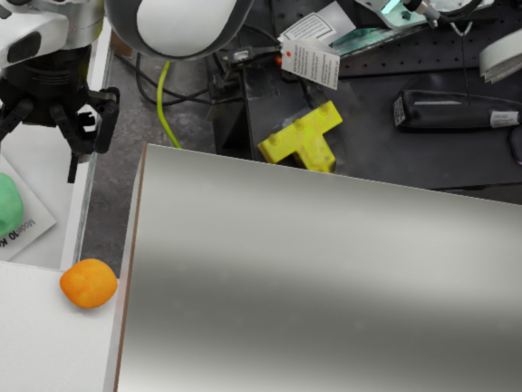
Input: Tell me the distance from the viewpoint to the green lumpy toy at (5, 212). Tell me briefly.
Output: 1.21 m, roughly.
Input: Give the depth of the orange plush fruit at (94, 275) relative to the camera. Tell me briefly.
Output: The orange plush fruit at (94, 275) sits about 1.07 m away.
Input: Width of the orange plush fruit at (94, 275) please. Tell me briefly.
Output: Around 0.05 m, I'd say.
